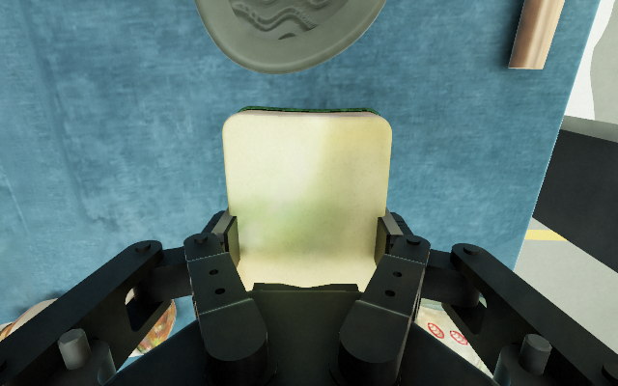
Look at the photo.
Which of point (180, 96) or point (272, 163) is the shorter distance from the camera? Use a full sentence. Point (180, 96) and point (272, 163) differ in depth, and the closer of them is point (272, 163).
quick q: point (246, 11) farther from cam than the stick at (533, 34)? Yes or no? no
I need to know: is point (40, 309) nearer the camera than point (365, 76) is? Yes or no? no
